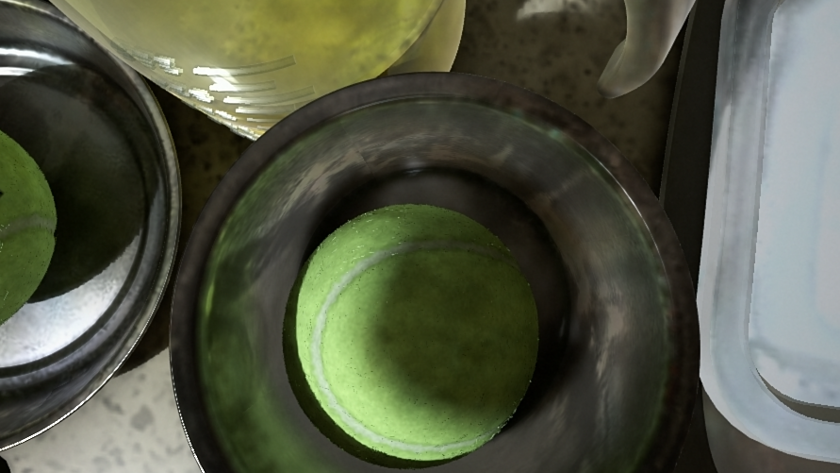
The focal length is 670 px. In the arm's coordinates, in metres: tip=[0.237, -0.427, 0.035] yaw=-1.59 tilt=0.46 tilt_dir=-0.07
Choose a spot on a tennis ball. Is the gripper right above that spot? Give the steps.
Tennis ball: at (412, 289)
Where the gripper would land: (451, 354)
Gap right in the picture ≈ -0.008 m
Gap up in the picture ≈ 0.014 m
Picture right, in the arm's axes = (cos(yaw), sin(yaw)) = (cos(-1.59), sin(-1.59)) = (-0.019, -1.000)
Picture up, in the arm's axes = (-sin(yaw), cos(yaw)) = (1.000, -0.019)
Move = gap right × picture right + gap up × picture up = -0.008 × (-0.019, -1.000) + 0.014 × (1.000, -0.019) = (0.014, 0.008) m
Goal = tip + move = (0.237, -0.427) + (0.014, 0.008) = (0.251, -0.419) m
Distance to move = √(0.014² + 0.008²) = 0.016 m
Lined up (within 0.02 m)? 0.016 < 0.02, so yes
